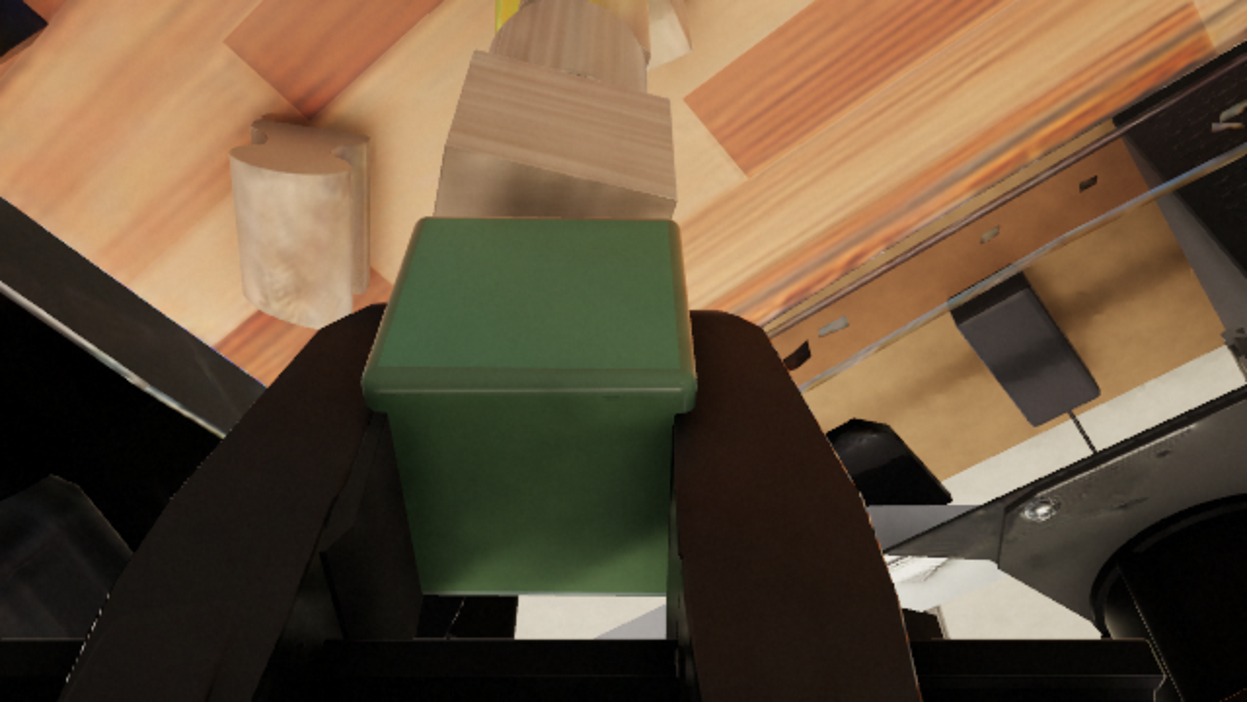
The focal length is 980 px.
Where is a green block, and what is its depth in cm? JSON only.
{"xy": [562, 463], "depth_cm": 8.8}
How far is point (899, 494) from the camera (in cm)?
37.6
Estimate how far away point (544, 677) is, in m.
0.072
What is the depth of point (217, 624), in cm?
6.6
